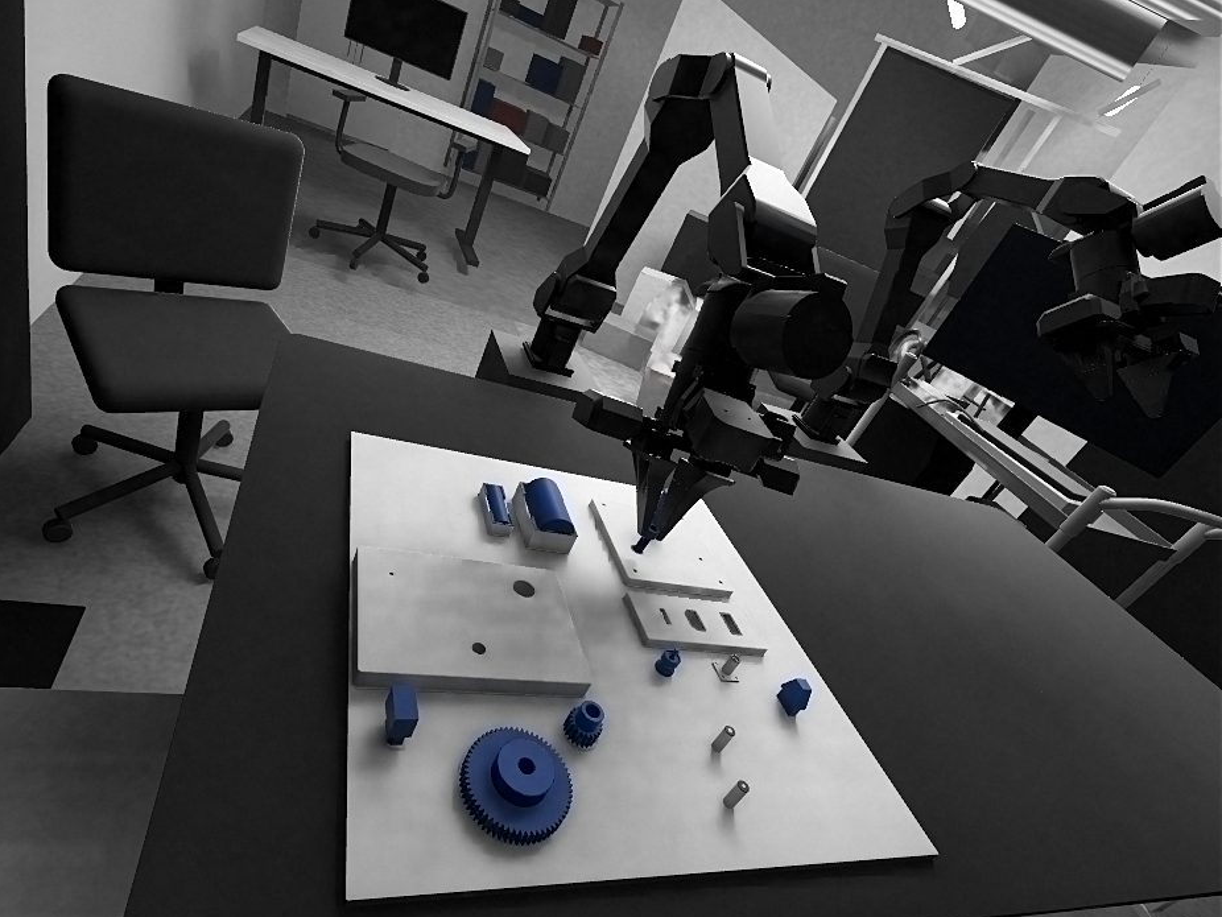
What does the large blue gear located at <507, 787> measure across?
About 6.1 centimetres
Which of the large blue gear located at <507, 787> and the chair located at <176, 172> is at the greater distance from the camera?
The chair
